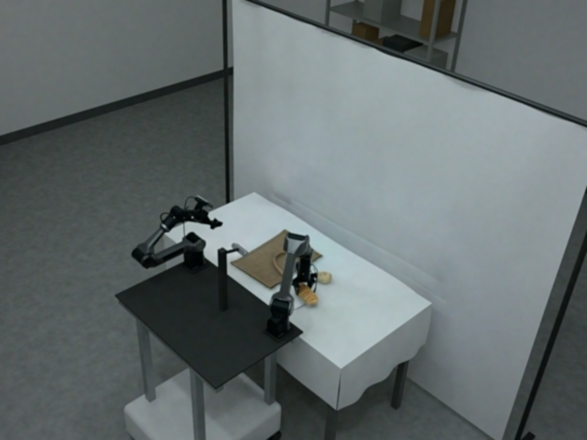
(1) Now find how far point (119, 419) is from the long bread at (308, 294).
Solution: 4.0 feet
(2) Now find how far point (183, 333) is from point (415, 325).
Solution: 3.6 feet
(3) Now find how far point (240, 340) is from point (409, 335).
Solution: 2.7 feet
(4) Now find how far point (181, 265) is from point (152, 344).
Solution: 3.0 feet
(5) Give the depth of the long bread at (308, 294) relative to the camera.
Solution: 10.4 feet
(6) What's the distance from my viewpoint to point (119, 419)?
Solution: 11.5 feet
(7) distance from camera to point (240, 340)?
Solution: 9.4 feet
